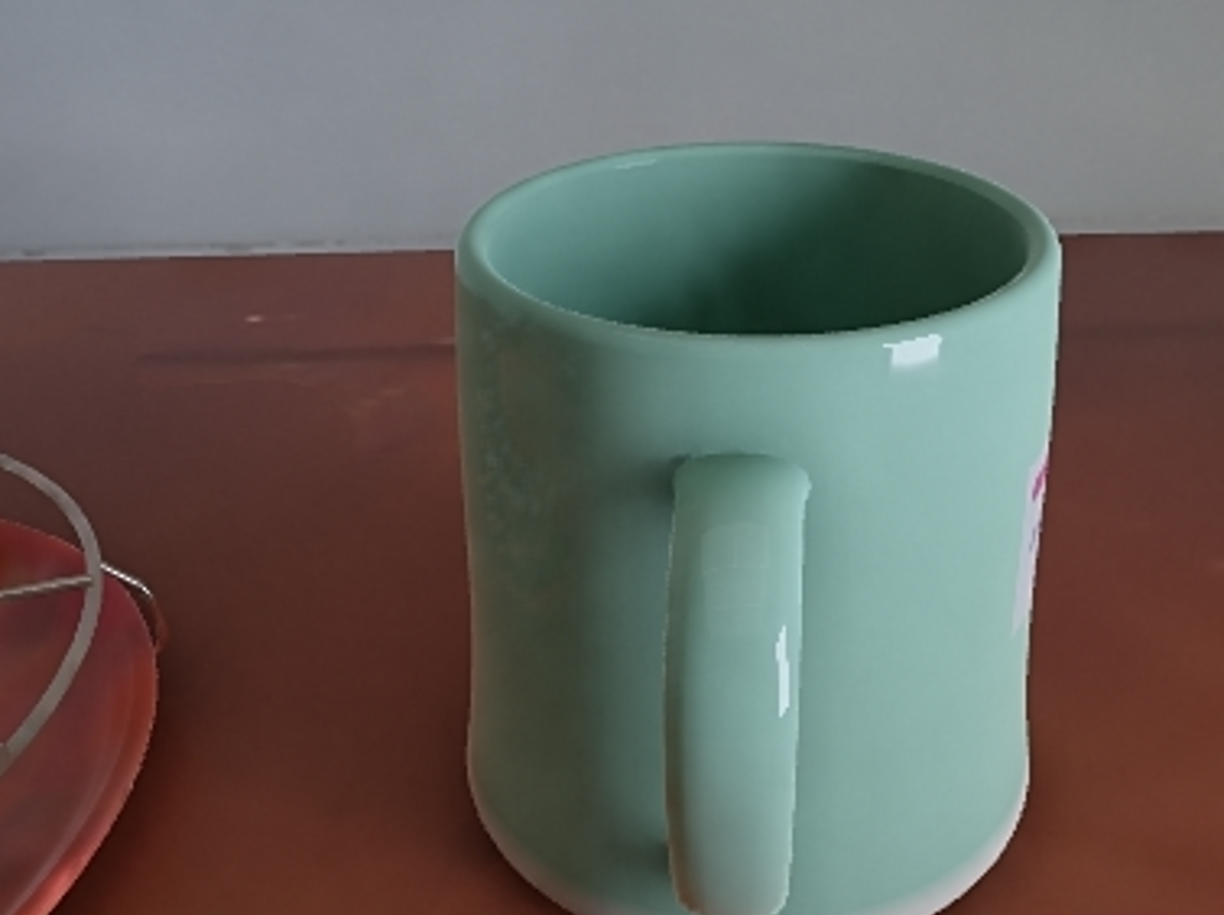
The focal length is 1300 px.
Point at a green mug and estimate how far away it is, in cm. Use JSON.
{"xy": [852, 455], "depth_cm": 15.5}
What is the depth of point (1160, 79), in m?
0.43
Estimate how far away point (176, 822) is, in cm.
22.2
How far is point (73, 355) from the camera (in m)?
0.39
